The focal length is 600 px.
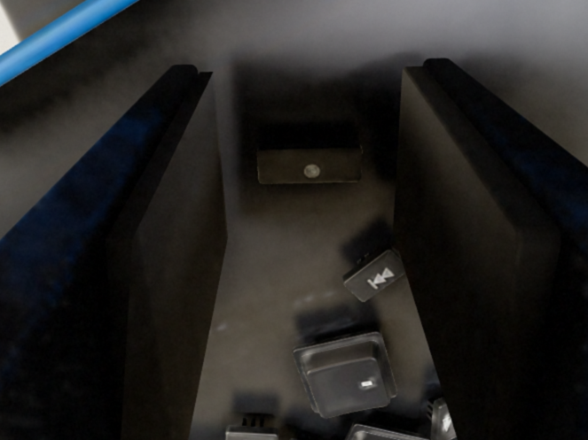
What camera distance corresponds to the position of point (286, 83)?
0.099m

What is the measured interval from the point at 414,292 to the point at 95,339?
51mm

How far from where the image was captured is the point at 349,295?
0.119 meters

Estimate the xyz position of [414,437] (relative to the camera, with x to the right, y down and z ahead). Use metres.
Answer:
(0.026, 0.047, 0.128)

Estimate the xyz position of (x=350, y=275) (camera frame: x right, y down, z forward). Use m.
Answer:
(0.010, 0.010, 0.109)

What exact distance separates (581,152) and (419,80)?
0.139 feet

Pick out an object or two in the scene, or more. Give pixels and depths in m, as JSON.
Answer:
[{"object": "small dark block", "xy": [345, 156], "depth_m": 0.098}]

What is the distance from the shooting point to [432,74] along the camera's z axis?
0.082m

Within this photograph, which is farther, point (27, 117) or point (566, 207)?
point (27, 117)

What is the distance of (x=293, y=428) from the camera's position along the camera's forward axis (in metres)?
0.136

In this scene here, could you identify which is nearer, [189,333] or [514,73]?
[189,333]

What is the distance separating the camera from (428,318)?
7.4cm

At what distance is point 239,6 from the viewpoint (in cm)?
9.4

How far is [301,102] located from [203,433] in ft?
0.264

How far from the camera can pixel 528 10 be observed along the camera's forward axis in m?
0.094

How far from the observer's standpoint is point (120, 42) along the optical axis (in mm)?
96

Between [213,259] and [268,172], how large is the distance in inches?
0.87

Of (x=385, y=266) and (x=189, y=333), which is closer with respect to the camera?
(x=189, y=333)
